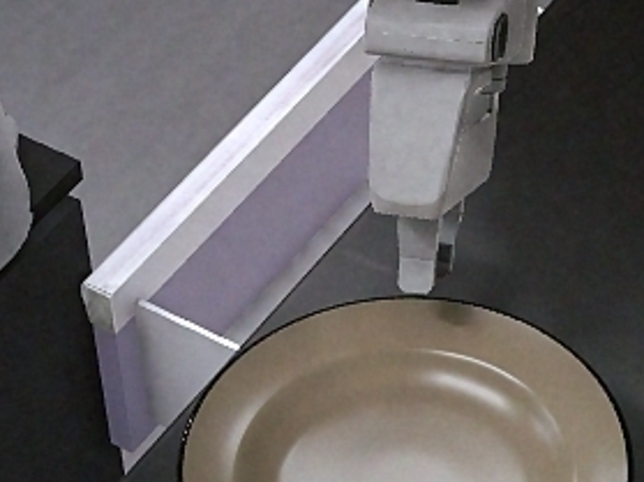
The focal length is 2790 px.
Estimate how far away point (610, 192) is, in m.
1.599
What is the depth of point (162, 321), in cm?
169.2
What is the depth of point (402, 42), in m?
1.367
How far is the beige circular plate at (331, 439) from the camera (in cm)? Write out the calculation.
Real size ≈ 22.9 cm
Edge pixels: (176, 472), (634, 472)
Apparent size = 634 − 176 = 458 px
Distance from the camera = focal length × real size ÷ apparent size = 2790 × 22.9 ÷ 458 = 139.5 cm
